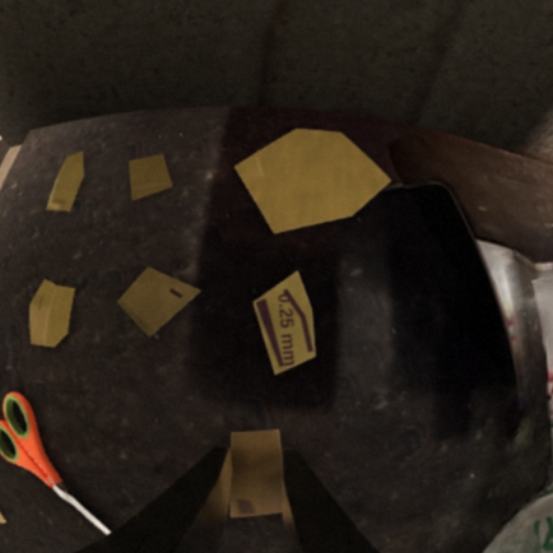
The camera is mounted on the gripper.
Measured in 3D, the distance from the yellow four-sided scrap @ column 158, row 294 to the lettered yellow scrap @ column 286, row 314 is 6 cm.
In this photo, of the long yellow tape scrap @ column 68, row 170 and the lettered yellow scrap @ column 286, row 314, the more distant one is the long yellow tape scrap.
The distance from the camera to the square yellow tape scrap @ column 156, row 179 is 15 cm.
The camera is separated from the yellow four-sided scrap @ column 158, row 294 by 13 cm.
